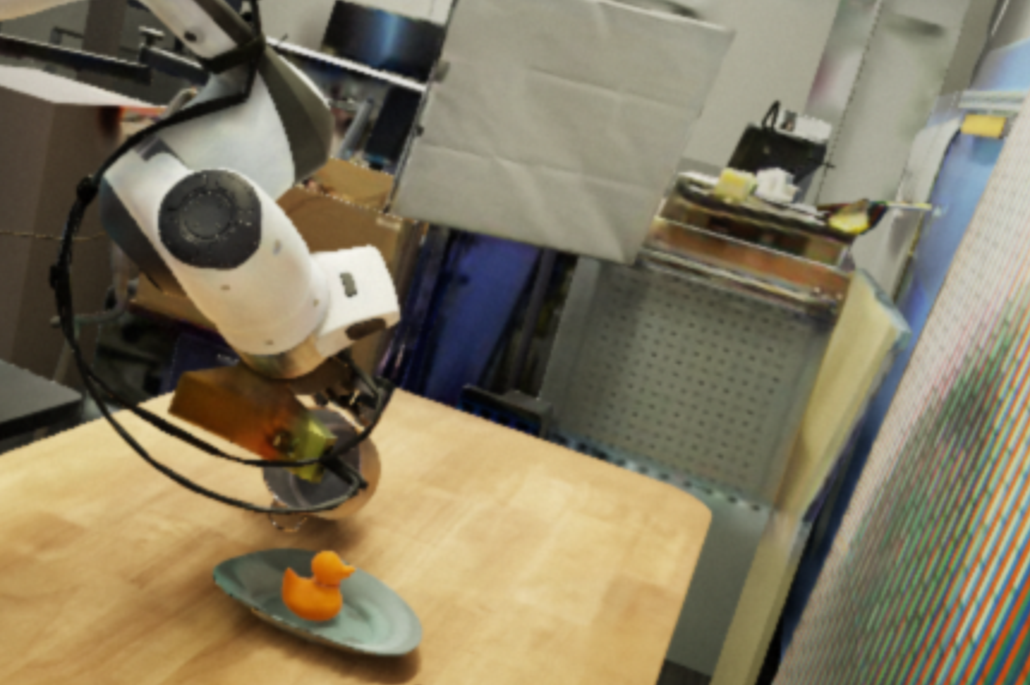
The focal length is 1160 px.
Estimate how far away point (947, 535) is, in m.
1.18
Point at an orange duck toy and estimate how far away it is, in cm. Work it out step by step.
Location: (305, 604)
Edge pixels: (304, 617), (326, 551)
Size in the image = √((326 - 304)² + (617 - 551)²) = 70 px
Physical size ≈ 5.2 cm
Distance from the camera = focal length × physical size / size in the image = 1160 × 5.2 / 70 = 86.2 cm
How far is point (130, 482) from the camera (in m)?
1.06
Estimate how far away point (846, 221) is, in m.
2.40
